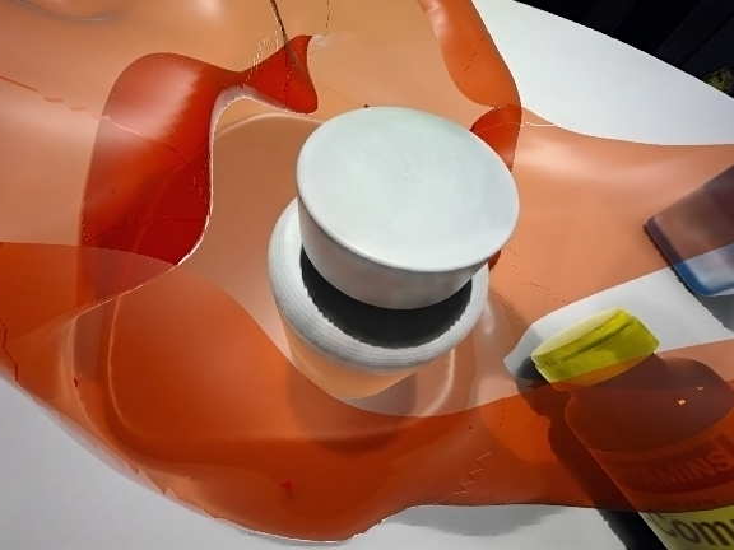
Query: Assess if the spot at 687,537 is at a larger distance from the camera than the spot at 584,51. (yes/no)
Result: No.
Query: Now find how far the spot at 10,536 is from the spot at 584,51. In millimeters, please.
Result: 552 mm.
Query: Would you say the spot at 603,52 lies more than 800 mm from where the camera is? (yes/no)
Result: No.
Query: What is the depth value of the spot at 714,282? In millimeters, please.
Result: 174 mm.
